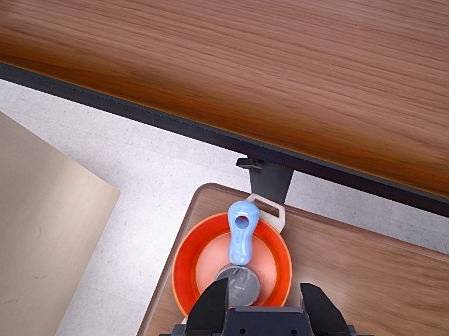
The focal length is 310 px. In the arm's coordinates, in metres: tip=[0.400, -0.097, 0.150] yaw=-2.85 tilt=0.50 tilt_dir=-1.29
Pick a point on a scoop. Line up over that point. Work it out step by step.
Scoop: at (240, 290)
Going straight down, the gripper lands at: (264, 293)
Gap right in the image ≈ -0.019 m
Gap up in the image ≈ 0.003 m
Image right, in the arm's axes = (cos(yaw), sin(yaw)) = (cos(-2.85), sin(-2.85)) = (-0.958, -0.287)
Image up, in the arm's axes = (-sin(yaw), cos(yaw)) = (0.287, -0.958)
Move = gap right × image right + gap up × image up = -0.019 × (-0.958, -0.287) + 0.003 × (0.287, -0.958) = (0.019, 0.003) m
Target = tip + move = (0.400, -0.097) + (0.019, 0.003) = (0.419, -0.094) m
Length of the move = √(0.019² + 0.003²) = 0.019 m
Already lined up (within 0.02 m)? 0.019 < 0.02, so yes
